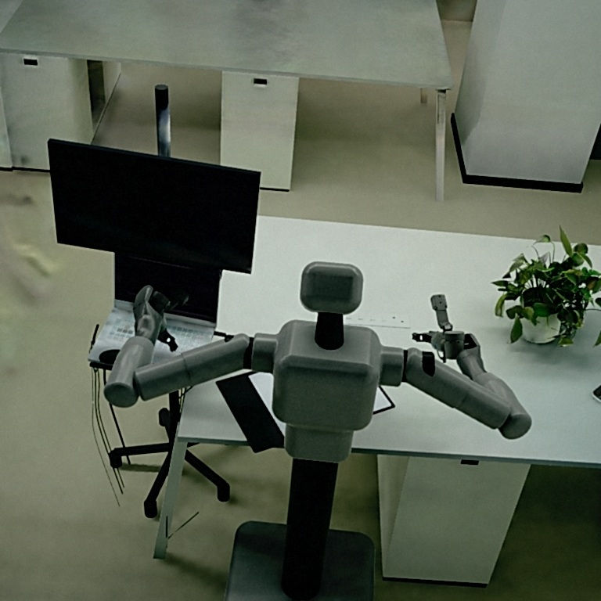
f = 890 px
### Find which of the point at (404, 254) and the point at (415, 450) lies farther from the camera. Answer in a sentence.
The more distant is the point at (404, 254).

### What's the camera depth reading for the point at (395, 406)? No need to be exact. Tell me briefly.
Roughly 2.9 meters from the viewpoint.

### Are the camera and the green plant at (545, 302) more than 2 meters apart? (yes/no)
Yes.

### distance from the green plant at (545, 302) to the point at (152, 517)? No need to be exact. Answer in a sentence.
My estimate is 1.6 meters.

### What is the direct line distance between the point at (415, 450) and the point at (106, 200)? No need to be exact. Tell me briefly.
1.2 meters or so.

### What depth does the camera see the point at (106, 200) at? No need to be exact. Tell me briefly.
2.5 meters.

